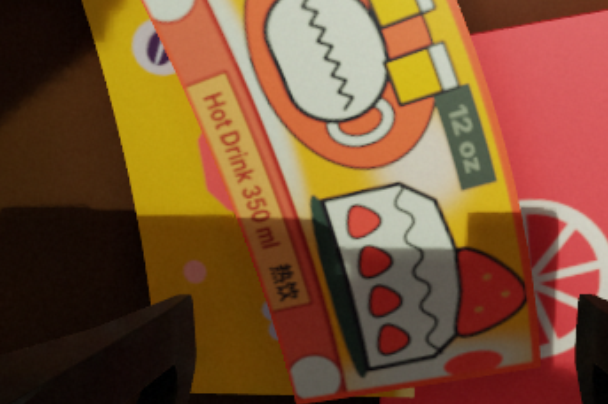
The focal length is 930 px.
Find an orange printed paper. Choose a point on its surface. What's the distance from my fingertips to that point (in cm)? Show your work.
Where the fingertips would meet: at (385, 325), depth: about 17.2 cm
Orange printed paper: at (364, 22), depth: about 18.3 cm
Forward = object depth - fingertip depth = 18.3 - 17.2 = 1.1 cm
Right of the fingertips: about -0.4 cm
Down from the fingertips: about -5.7 cm
Straight-line distance = sqrt(forward^2 + right^2 + down^2) = sqrt(1.1^2 + (-0.4)^2 + (-5.7)^2) = 5.8 cm
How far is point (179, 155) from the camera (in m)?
0.193
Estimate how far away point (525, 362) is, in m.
0.205
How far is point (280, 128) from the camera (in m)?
0.189
